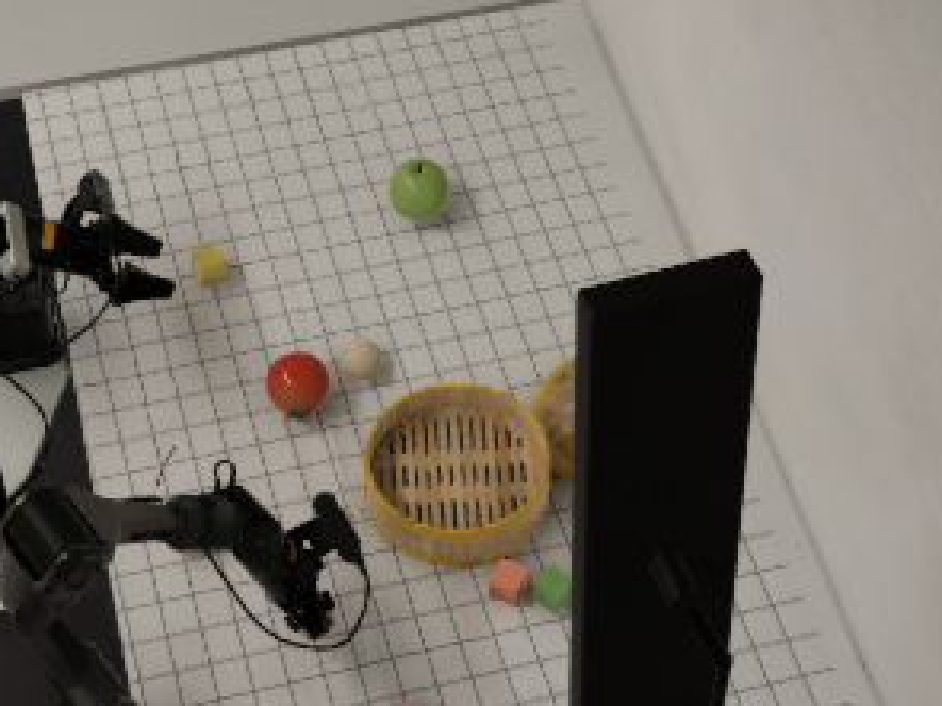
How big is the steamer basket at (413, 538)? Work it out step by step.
Real span ≈ 21.7 cm
Opposite edges: (364, 475), (548, 475)
Apparent span = 548 - 364 = 184 px
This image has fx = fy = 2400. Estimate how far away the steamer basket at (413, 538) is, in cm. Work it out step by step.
Distance = focal length · real span / apparent span = 2400 · 21.7 / 184 = 283.0 cm
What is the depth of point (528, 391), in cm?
294.8
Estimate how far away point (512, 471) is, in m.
2.866
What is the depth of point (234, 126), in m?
3.262
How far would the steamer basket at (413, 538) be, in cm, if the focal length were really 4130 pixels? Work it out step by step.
Distance = focal length · real span / apparent span = 4130 · 21.7 / 184 = 487.1 cm
